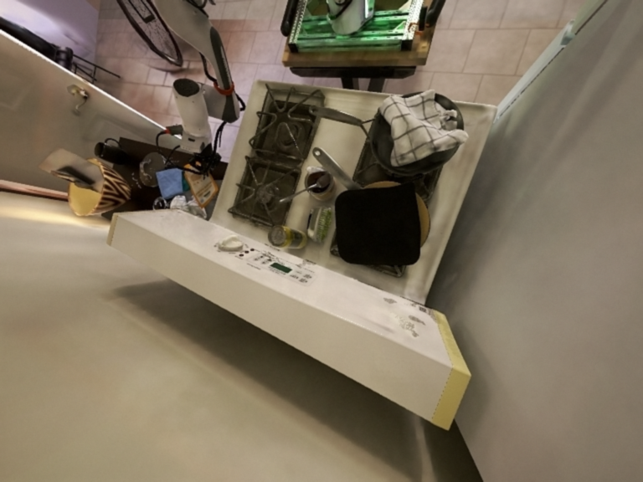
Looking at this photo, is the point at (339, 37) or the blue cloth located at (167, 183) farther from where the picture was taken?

The blue cloth located at (167, 183).

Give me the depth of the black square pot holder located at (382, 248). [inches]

16 inches.

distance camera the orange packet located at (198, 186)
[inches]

34 inches.

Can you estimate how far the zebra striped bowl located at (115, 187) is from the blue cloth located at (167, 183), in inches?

10 inches.

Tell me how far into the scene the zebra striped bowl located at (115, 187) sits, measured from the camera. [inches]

38 inches.

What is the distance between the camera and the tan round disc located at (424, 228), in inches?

16 inches.

